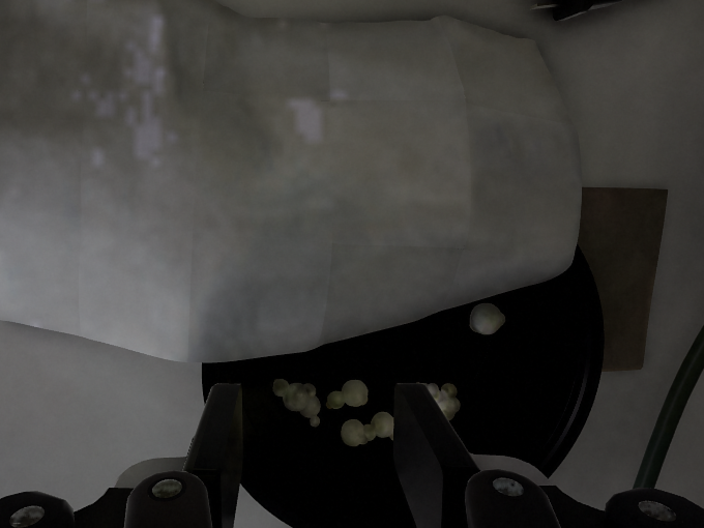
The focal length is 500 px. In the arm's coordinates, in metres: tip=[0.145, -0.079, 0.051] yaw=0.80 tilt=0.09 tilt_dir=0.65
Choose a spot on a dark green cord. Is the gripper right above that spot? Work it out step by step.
Dark green cord: pixel (683, 386)
Spot straight below the gripper: (287, 308)
Gap right in the picture ≈ 0.208 m
Gap up in the picture ≈ -0.057 m
Picture right, in the arm's axes = (cos(yaw), sin(yaw)) = (cos(0.80), sin(0.80)) = (0.697, 0.717)
Picture up, in the arm's axes = (-sin(yaw), cos(yaw)) = (-0.717, 0.697)
Move = gap right × picture right + gap up × picture up = 0.208 × (0.697, 0.717) + (-0.057) × (-0.717, 0.697) = (0.186, 0.109) m
Goal = tip + move = (0.145, -0.079) + (0.186, 0.109) = (0.331, 0.030) m
Length of the move = √(0.186² + 0.109²) = 0.216 m
Lined up (within 0.02 m)? 0.216 ≥ 0.02, so no
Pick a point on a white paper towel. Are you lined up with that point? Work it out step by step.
White paper towel: pixel (502, 184)
Spot straight below the gripper: (287, 308)
Gap right in the picture ≈ 0.088 m
Gap up in the picture ≈ 0.050 m
Picture right, in the arm's axes = (cos(yaw), sin(yaw)) = (cos(0.80), sin(0.80)) = (0.697, 0.717)
Picture up, in the arm's axes = (-sin(yaw), cos(yaw)) = (-0.717, 0.697)
Move = gap right × picture right + gap up × picture up = 0.088 × (0.697, 0.717) + 0.050 × (-0.717, 0.697) = (0.025, 0.098) m
Goal = tip + move = (0.145, -0.079) + (0.025, 0.098) = (0.170, 0.019) m
Length of the move = √(0.025² + 0.098²) = 0.101 m
Lined up (within 0.02 m)? 0.101 ≥ 0.02, so no
